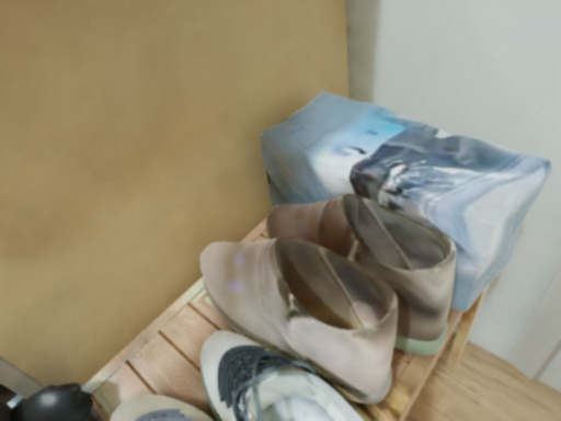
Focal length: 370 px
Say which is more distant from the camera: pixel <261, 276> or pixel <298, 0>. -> Pixel <298, 0>.
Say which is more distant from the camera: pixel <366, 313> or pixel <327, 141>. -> Pixel <327, 141>.
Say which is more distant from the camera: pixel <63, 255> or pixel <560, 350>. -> Pixel <560, 350>.
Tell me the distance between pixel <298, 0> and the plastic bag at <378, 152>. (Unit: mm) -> 230 millimetres.
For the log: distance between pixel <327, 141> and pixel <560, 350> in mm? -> 594 millimetres.
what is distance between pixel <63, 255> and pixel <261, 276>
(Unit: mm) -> 190 millimetres.
